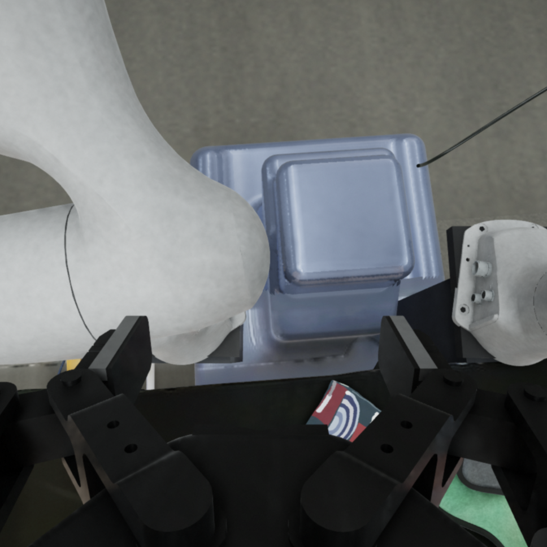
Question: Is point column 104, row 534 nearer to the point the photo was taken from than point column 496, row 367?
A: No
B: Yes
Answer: B: Yes

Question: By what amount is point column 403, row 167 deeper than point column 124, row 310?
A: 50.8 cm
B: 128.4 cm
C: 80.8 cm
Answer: C: 80.8 cm

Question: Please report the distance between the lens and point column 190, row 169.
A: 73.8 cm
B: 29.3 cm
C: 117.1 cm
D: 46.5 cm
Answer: B: 29.3 cm

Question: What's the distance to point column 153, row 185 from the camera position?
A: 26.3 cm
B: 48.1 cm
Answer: A: 26.3 cm

